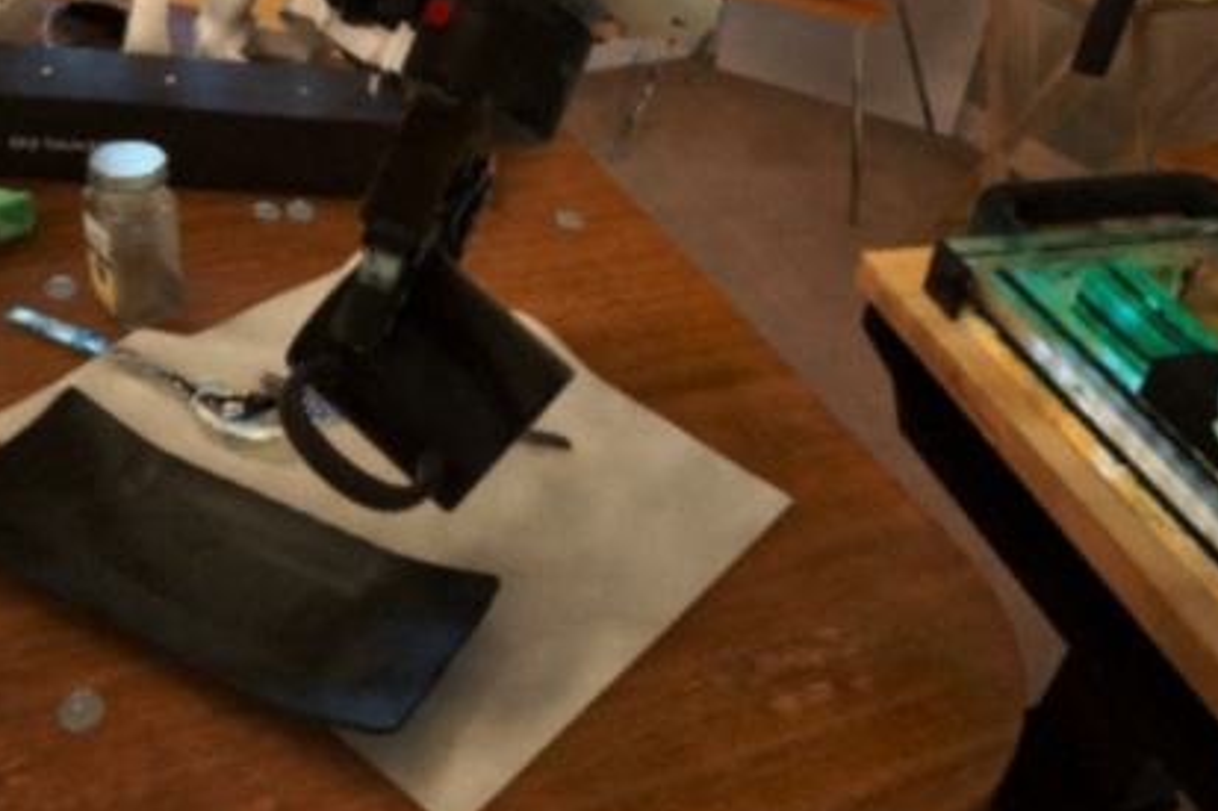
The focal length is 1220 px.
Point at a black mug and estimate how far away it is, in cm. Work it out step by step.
Location: (437, 343)
Opposite edges: (322, 480), (489, 294)
Size in pixels = √((489 − 322)² + (480 − 294)²) = 250 px
Real size ≈ 10.6 cm
Depth = focal length × real size ÷ size in pixels = 1220 × 10.6 ÷ 250 = 51.7 cm
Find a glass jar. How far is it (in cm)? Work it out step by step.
Location: (151, 243)
Opposite edges: (91, 259), (179, 252)
Size in pixels = √((179 − 91)² + (259 − 252)²) = 88 px
Real size ≈ 5.1 cm
Depth = focal length × real size ÷ size in pixels = 1220 × 5.1 ÷ 88 = 70.7 cm
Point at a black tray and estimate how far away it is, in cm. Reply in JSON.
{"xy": [266, 638], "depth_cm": 55.2}
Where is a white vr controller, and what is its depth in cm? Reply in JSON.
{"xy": [89, 4], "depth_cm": 101.8}
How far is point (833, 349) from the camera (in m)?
2.193
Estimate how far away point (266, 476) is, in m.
0.650
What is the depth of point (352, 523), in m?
0.629
